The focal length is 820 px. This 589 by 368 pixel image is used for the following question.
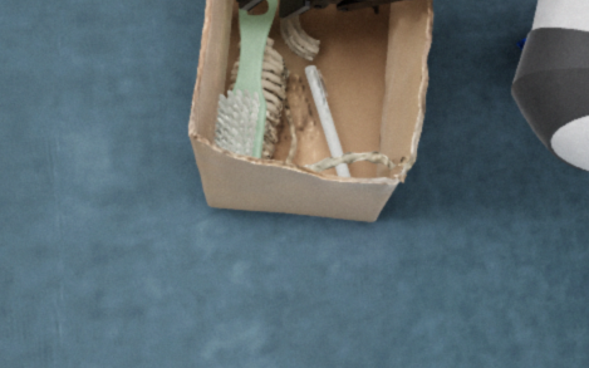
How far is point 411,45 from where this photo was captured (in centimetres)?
53.7

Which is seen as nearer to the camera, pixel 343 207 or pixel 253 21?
pixel 343 207

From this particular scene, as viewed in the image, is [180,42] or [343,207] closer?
[343,207]

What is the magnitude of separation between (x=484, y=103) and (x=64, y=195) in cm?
33.8

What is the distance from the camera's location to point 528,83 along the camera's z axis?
1.204ft

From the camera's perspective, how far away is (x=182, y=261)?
613mm

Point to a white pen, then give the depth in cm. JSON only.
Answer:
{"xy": [332, 135], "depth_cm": 63.1}

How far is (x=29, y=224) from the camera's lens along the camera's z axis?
611 millimetres

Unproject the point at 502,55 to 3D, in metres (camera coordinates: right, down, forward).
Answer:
(0.171, -0.105, 0.675)

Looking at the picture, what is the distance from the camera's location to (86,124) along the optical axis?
2.076 feet

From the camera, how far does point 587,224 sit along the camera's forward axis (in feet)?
2.115

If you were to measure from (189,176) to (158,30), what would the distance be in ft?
0.405

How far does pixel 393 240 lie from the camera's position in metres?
0.629

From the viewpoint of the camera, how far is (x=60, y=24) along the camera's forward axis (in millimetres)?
651

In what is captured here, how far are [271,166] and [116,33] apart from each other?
0.244 m

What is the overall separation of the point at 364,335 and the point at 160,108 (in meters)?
0.235

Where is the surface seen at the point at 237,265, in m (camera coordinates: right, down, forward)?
(-0.043, 0.061, 0.615)
